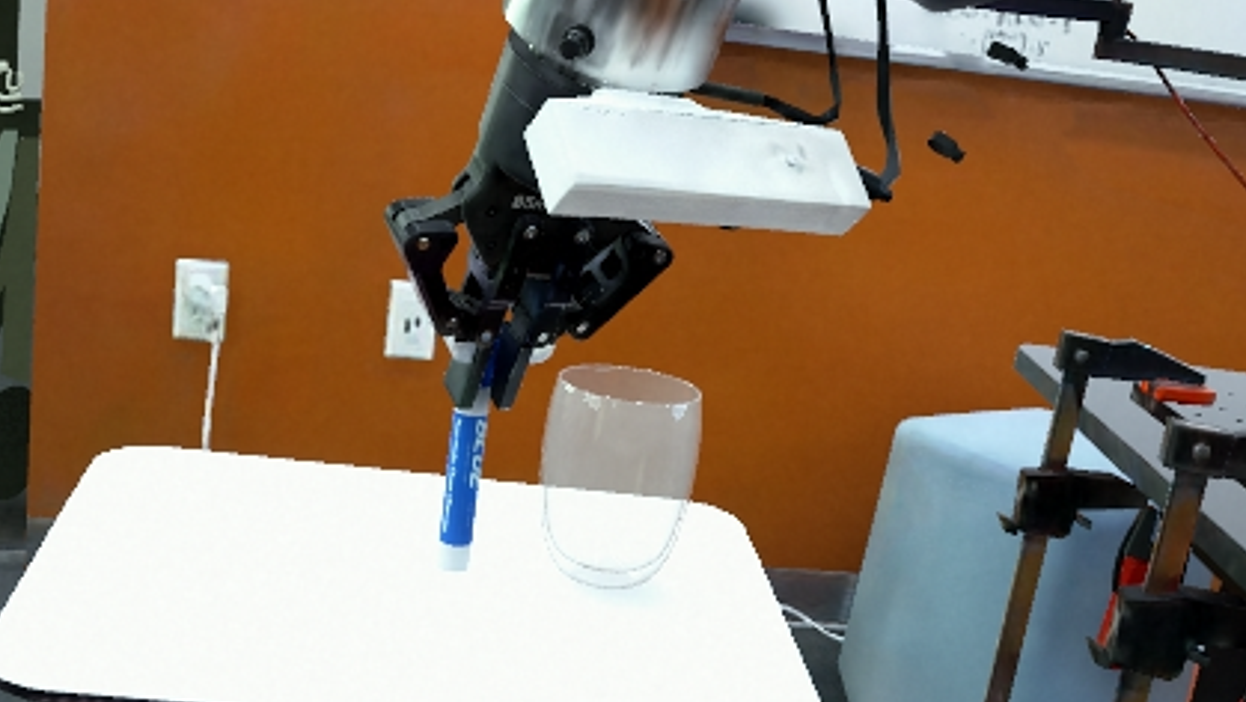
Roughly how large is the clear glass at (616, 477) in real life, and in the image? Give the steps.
Physical size: about 13.2 cm
Edges: (600, 588), (632, 369)
Size in pixels = sqrt((632 - 600)^2 + (588 - 369)^2) = 221 px
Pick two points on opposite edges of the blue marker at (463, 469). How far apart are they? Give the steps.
Physical size: about 7.9 cm
Edges: (451, 570), (471, 410)
Size in pixels = sqrt((471 - 451)^2 + (570 - 410)^2) = 161 px
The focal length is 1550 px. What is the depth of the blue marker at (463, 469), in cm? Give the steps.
Depth = focal length * physical size / size in pixels = 1550 * 7.9 / 161 = 76.1 cm
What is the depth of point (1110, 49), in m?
1.41
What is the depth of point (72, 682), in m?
0.69
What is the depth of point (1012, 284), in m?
2.44
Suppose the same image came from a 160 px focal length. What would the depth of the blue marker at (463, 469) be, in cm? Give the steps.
Depth = focal length * physical size / size in pixels = 160 * 7.9 / 161 = 7.9 cm
